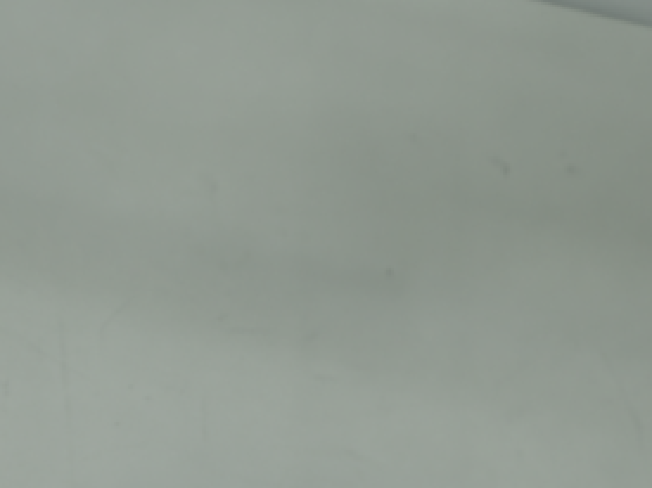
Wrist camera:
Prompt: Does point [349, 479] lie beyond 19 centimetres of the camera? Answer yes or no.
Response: Yes

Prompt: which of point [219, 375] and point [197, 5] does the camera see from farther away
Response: Point [197, 5]

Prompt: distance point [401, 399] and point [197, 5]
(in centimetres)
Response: 20.4 centimetres

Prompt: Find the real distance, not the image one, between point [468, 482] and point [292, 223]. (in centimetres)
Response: 12.6 centimetres

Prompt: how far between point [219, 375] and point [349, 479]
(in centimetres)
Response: 6.5 centimetres

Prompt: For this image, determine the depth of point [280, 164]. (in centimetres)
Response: 29.9 centimetres

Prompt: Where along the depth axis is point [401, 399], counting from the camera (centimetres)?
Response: 26.7 centimetres

